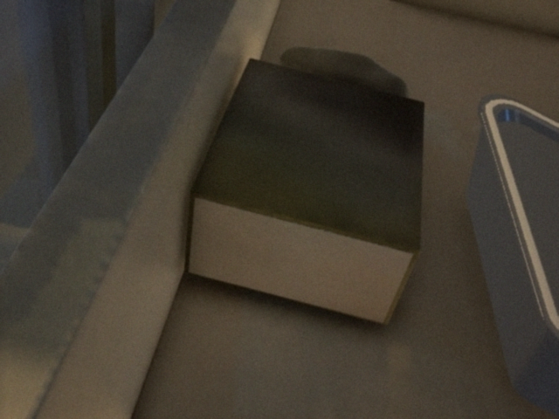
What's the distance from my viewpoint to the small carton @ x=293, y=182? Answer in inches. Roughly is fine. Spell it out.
seven inches
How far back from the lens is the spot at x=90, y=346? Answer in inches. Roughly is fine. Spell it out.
four inches
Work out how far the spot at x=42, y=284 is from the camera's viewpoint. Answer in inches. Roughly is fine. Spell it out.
four inches
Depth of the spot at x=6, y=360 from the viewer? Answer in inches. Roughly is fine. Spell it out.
four inches
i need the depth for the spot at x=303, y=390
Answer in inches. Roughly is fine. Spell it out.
seven inches
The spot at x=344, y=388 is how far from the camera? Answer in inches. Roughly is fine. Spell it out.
seven inches
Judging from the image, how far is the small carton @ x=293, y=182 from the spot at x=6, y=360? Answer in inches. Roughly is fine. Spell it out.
four inches
